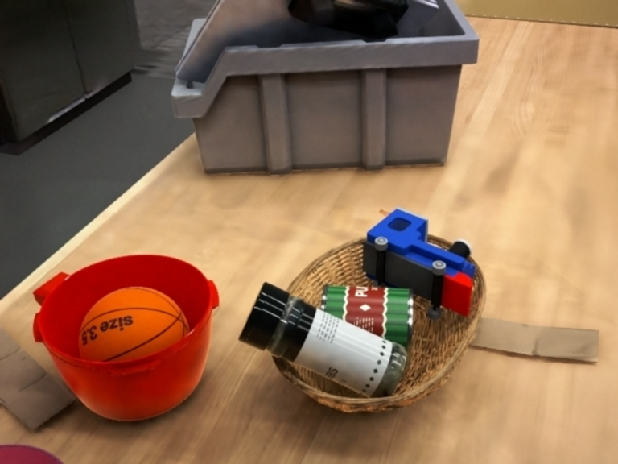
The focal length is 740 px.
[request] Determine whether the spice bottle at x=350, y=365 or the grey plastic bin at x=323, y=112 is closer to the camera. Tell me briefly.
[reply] The spice bottle sits closer.
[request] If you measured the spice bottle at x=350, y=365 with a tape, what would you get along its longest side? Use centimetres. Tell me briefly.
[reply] Estimated 9.9 centimetres.
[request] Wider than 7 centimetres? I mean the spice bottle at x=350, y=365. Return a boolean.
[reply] false
